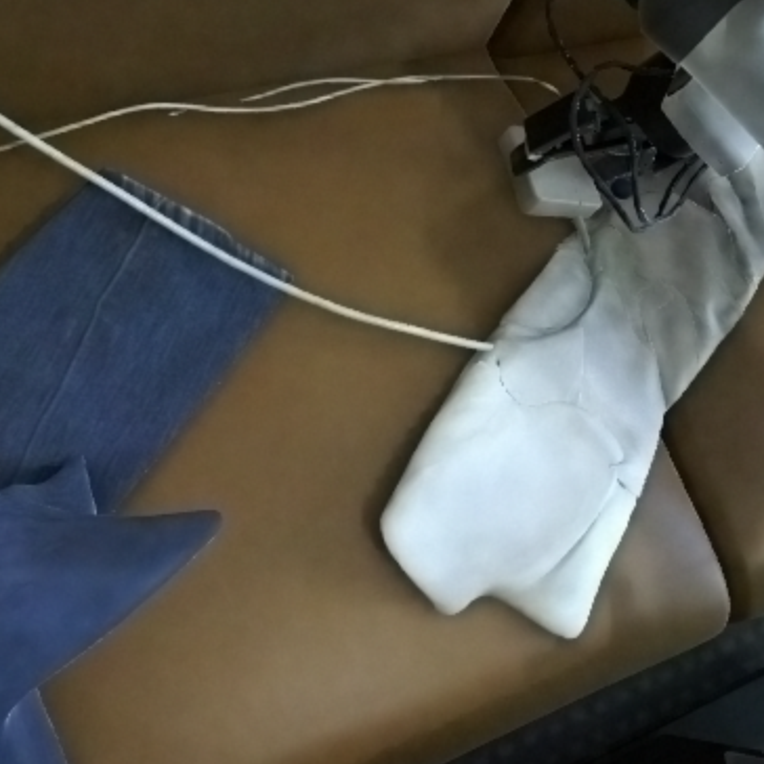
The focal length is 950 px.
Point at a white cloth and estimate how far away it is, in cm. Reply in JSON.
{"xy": [511, 513], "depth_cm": 63.0}
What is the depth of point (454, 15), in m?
0.739
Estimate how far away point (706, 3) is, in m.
0.461
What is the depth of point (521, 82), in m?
0.870
